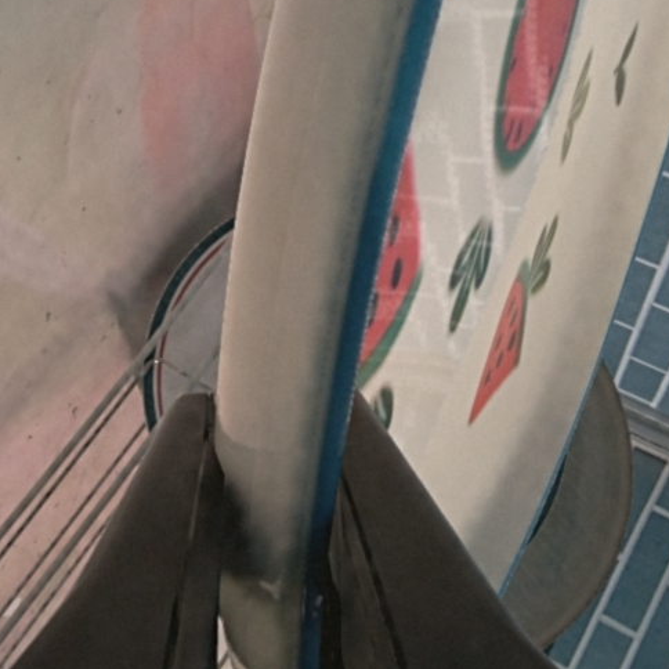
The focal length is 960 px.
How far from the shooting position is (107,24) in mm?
307

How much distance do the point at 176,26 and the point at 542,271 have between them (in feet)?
0.62

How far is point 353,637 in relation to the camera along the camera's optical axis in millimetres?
62

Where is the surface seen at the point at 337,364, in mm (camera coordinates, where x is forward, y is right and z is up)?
(60, 0, -2)

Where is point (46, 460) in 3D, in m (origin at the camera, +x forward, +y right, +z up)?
(0.392, -0.120, -0.053)

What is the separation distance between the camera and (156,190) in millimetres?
379

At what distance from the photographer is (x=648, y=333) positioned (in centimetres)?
87.8

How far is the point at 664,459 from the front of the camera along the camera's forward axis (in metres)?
1.03

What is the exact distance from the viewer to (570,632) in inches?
38.26

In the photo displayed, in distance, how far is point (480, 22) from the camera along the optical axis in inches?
4.54

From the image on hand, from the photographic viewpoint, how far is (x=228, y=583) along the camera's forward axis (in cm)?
7.9

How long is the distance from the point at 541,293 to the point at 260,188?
16.4 cm

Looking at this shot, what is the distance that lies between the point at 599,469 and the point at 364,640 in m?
0.40

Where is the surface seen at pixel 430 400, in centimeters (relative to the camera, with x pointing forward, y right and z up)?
(15.5, 1.5, -1.0)

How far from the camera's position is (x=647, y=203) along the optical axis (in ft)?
0.80
